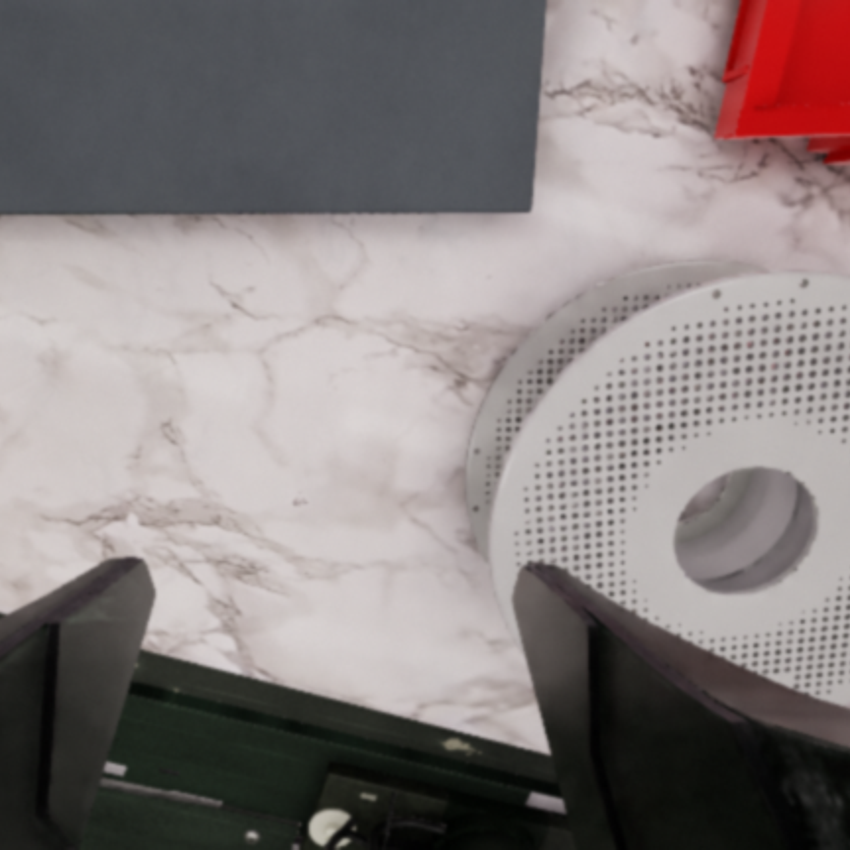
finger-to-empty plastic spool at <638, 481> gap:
16 cm
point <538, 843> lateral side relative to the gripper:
right
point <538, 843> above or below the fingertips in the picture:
below
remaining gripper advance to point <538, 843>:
2 cm
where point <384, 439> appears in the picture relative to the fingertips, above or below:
above
